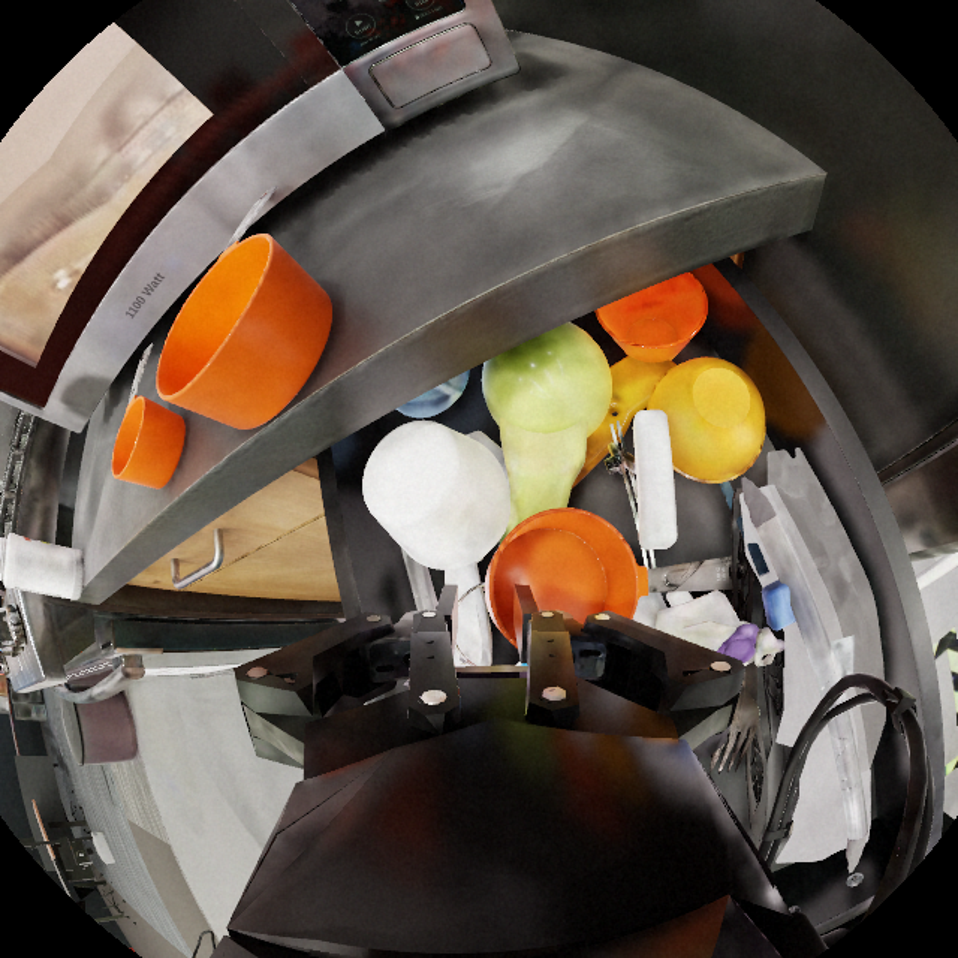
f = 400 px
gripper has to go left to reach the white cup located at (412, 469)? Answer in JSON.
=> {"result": true}
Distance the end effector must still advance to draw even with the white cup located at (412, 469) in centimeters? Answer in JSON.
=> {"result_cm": 3.6}
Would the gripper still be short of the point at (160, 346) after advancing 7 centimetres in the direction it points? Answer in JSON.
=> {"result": true}
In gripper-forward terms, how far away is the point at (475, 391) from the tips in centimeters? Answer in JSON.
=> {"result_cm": 12.1}
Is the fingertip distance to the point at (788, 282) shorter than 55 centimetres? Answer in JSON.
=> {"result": true}
